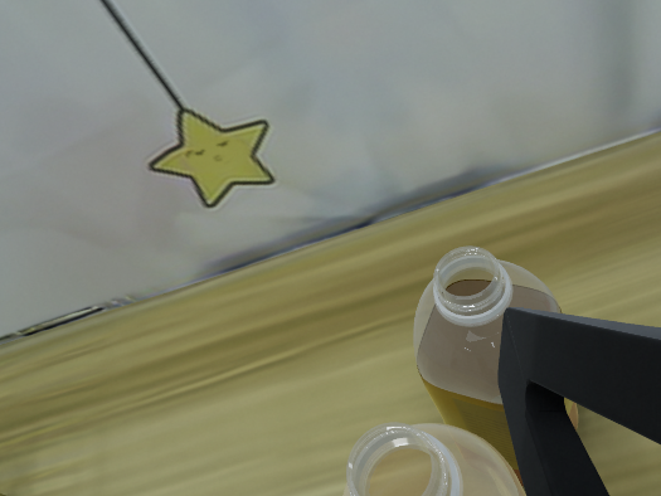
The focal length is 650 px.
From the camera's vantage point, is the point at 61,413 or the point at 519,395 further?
the point at 61,413

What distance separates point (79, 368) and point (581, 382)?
0.508 metres

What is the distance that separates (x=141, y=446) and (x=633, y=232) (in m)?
0.366

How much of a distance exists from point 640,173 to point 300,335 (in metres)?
0.264

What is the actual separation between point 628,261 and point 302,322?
223mm

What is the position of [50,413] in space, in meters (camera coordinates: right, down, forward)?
(-0.217, 0.129, 0.504)

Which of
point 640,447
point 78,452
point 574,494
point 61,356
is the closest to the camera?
point 574,494

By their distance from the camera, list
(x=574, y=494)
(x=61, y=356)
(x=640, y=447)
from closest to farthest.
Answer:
(x=574, y=494) < (x=640, y=447) < (x=61, y=356)

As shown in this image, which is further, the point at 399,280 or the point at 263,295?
the point at 263,295

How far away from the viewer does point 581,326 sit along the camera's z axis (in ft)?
0.251

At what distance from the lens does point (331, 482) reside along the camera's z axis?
1.292 feet

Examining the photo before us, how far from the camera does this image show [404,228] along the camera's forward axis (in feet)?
1.612

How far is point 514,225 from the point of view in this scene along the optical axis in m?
0.458

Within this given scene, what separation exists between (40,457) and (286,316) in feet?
0.690

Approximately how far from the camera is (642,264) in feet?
1.337

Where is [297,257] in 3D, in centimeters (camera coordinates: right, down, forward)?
(-2.6, 0.7, 51.1)

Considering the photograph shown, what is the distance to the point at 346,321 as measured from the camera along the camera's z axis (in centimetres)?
45.9

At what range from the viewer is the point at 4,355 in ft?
1.841

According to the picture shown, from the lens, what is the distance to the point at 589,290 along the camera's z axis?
1.345ft

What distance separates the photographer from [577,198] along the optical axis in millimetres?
454

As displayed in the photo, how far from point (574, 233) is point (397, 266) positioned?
0.124m

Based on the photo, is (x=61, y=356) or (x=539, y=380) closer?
(x=539, y=380)

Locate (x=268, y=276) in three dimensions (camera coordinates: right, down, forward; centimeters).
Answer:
(-4.9, 2.2, 51.0)
